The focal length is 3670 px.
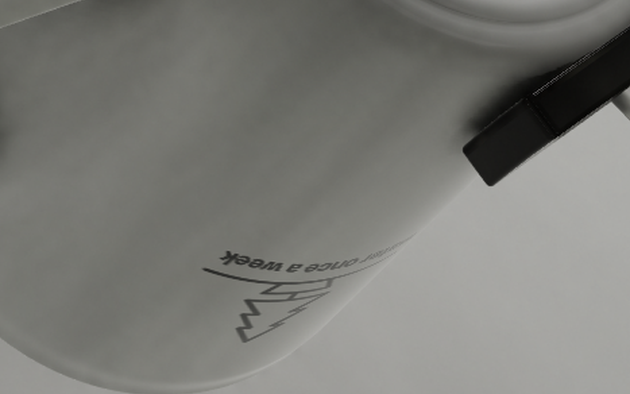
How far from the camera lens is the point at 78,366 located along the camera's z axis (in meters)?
0.58

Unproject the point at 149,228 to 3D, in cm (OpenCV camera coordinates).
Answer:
(-2.5, 0.5, 54.4)

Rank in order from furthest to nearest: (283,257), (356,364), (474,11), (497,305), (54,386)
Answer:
(497,305) > (356,364) > (54,386) > (283,257) > (474,11)

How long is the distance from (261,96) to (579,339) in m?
0.44

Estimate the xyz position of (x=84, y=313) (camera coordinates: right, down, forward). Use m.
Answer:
(-0.036, 0.018, 0.569)

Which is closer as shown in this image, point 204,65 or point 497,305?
point 204,65

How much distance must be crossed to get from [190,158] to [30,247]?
47mm

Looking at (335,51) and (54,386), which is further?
(54,386)

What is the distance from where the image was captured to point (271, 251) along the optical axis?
0.54 m

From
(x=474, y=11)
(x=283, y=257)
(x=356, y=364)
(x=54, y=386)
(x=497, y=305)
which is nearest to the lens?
(x=474, y=11)

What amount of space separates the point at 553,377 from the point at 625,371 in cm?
3.7

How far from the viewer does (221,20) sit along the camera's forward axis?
0.50 meters

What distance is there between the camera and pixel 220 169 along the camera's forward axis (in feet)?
1.72

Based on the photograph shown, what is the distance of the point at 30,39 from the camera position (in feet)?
1.78

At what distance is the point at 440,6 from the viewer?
0.49 meters

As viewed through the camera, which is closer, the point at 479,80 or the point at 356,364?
the point at 479,80

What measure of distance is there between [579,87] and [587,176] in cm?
50.1

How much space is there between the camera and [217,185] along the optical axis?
0.53m

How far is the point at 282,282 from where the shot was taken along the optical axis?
0.55m

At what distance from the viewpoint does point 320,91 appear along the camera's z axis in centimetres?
50.2

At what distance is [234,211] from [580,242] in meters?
0.45

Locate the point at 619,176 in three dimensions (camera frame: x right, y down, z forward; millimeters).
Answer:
(84, -6, 1013)

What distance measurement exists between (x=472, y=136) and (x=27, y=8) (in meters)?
0.07
